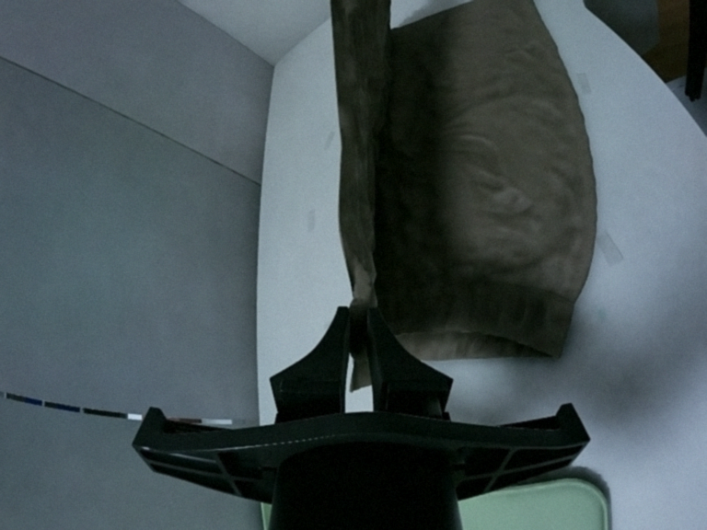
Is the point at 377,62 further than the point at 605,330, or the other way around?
the point at 377,62

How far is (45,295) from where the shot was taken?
25.0 cm

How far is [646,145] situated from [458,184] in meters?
0.190

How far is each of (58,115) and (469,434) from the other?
540mm

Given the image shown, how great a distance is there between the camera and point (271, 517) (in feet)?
0.243

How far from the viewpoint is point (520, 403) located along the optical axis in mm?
228

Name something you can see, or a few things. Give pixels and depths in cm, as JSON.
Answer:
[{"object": "brown-grey cloth", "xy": [476, 215], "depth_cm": 29.7}]

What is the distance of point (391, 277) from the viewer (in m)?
0.324

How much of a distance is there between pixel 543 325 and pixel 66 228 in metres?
0.481

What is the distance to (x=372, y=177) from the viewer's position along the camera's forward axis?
34.9 cm

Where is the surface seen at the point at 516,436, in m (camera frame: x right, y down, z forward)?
(0.051, 0.054, 0.088)

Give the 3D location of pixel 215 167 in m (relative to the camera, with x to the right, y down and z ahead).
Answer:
(-0.230, -0.164, 0.519)

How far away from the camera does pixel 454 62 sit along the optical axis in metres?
0.361

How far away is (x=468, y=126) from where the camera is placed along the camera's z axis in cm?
31.6

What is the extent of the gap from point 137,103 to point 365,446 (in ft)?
1.855

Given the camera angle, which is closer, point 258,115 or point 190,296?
point 190,296

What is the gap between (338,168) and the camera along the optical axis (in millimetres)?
450

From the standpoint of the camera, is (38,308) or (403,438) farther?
(38,308)
